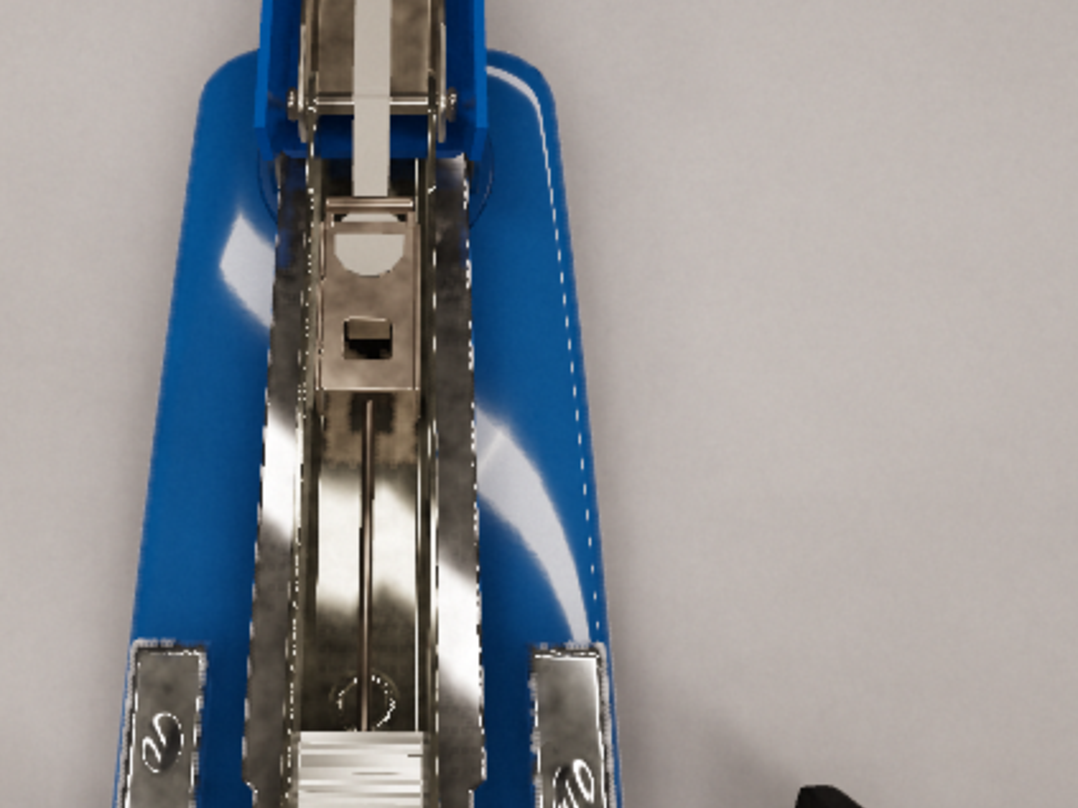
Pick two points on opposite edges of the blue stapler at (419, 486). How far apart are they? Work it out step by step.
Real size ≈ 5.4 cm
Edges: (145, 486), (596, 486)
Apparent size = 596 − 145 = 451 px
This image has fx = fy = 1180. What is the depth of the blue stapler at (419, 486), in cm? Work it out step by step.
Distance = focal length × real size / apparent size = 1180 × 5.4 / 451 = 14.1 cm
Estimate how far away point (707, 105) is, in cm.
17.1
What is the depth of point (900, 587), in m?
0.15
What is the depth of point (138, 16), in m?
0.18
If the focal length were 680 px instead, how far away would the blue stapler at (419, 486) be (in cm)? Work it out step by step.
Distance = focal length × real size / apparent size = 680 × 5.4 / 451 = 8.1 cm
